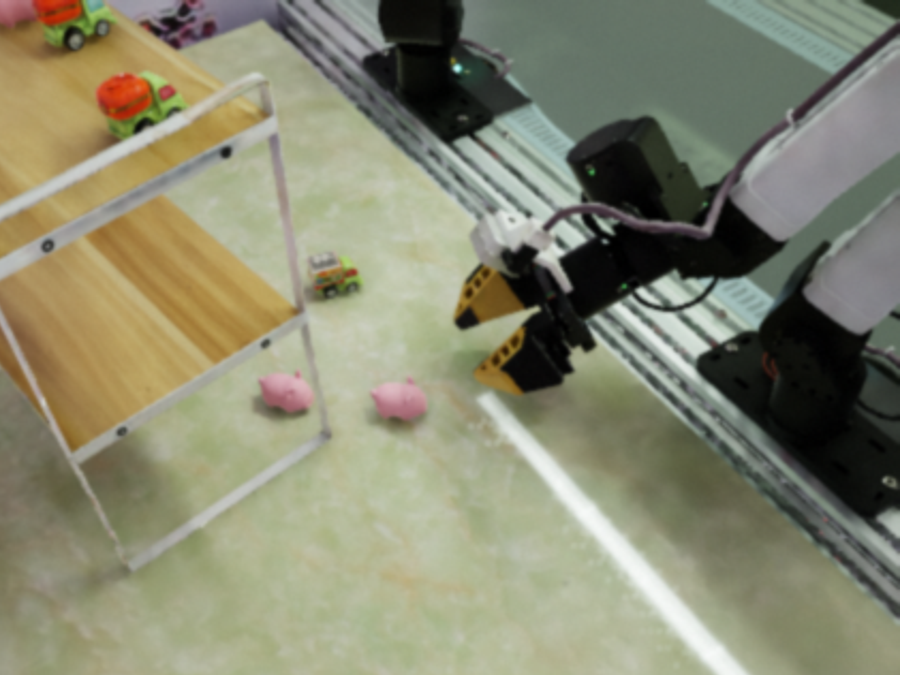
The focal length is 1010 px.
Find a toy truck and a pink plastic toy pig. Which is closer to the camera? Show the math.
Toy truck: pixel (321, 274), depth ≈ 98.0 cm
Pink plastic toy pig: pixel (413, 400), depth ≈ 88.0 cm
Depths: 88.0 < 98.0
Closer to the camera: pink plastic toy pig
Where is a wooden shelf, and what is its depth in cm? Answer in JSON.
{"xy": [86, 263], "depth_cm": 82.0}
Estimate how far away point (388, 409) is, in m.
0.88
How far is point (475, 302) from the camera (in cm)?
88.2
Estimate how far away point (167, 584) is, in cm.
80.7
